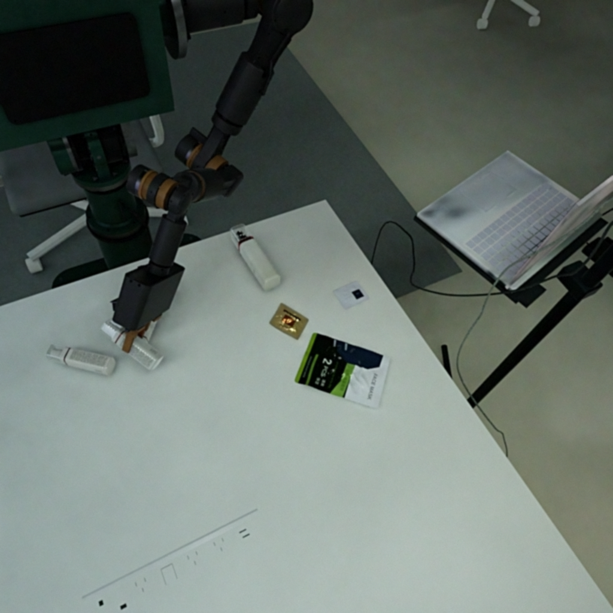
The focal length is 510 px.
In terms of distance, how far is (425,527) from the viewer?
85.8 centimetres

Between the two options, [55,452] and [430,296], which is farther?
[430,296]

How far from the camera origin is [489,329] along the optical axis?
196.9 centimetres

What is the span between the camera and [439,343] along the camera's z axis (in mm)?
1918

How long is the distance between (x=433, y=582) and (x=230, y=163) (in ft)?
6.350

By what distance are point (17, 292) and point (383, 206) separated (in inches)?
59.11

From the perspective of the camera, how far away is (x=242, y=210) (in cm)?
217.6

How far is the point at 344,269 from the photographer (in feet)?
3.702

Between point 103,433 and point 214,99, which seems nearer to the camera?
point 103,433

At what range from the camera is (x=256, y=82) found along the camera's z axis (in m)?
0.983

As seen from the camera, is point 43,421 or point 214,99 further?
point 214,99

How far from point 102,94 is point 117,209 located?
0.315 meters

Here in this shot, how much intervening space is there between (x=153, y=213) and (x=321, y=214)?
103.6cm

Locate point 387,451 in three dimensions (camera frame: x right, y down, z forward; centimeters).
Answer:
(14.5, 26.1, 92.1)

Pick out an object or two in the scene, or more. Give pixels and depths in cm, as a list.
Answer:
- face mask packet (328, 358): 100.3 cm
- small white sample packet (349, 300): 108.3 cm
- gold sachet (290, 327): 103.3 cm
- white cosmetic bottle (103, 363): 93.3 cm

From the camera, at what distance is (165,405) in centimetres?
93.3

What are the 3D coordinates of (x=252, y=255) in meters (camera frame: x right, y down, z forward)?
(-0.113, -0.107, 1.079)

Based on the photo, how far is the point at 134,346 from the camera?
91.6cm
